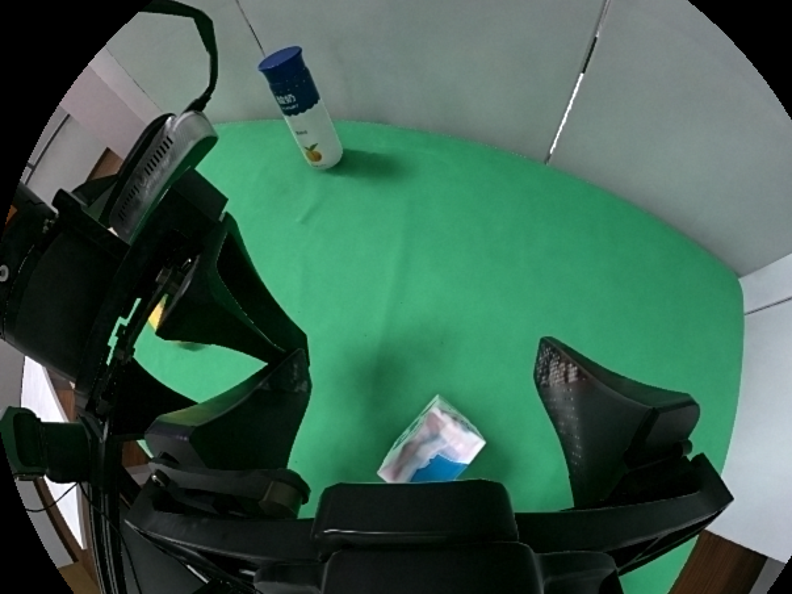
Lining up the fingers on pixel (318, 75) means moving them 0.136 metres to the left and 0.248 metres up.
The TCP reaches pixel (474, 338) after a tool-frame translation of 0.054 metres to the right, 0.071 metres down and 0.148 metres forward.
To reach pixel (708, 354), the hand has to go right.
